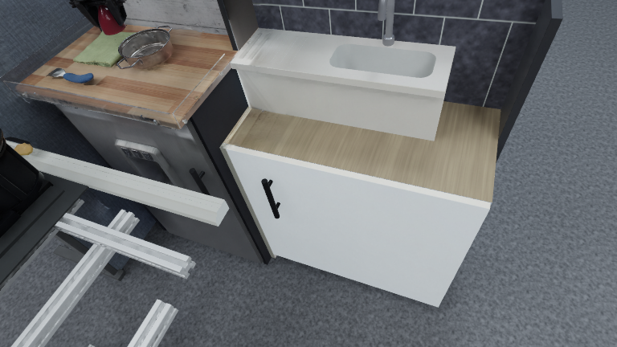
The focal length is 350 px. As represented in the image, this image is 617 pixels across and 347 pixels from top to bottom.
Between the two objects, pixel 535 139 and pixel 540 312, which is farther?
pixel 535 139

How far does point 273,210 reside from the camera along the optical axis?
2.390ft

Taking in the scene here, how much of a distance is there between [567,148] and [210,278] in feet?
3.983

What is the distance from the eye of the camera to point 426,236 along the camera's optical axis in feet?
2.080

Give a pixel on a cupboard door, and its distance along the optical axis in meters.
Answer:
(353, 242), 0.765 meters

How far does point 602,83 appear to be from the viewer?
131.6cm

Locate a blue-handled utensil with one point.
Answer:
[75,79]

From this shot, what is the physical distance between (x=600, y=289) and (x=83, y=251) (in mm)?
1334

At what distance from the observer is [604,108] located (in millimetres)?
1241

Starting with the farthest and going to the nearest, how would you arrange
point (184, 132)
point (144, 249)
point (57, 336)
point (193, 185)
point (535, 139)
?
point (535, 139) → point (57, 336) → point (193, 185) → point (184, 132) → point (144, 249)

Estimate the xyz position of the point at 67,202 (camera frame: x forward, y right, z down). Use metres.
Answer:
(0.459, -0.318, 0.038)

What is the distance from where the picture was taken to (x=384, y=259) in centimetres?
77.2

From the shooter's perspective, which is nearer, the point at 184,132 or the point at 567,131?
the point at 184,132

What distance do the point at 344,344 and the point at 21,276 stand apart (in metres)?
1.028

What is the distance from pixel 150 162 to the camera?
0.795 m

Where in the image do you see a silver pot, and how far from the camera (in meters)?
(136, 55), 0.681 meters

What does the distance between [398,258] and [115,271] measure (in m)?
0.833

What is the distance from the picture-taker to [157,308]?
14.90 inches

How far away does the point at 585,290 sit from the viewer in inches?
34.53

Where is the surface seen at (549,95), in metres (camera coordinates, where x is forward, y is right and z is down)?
(1.310, 0.907, -0.291)
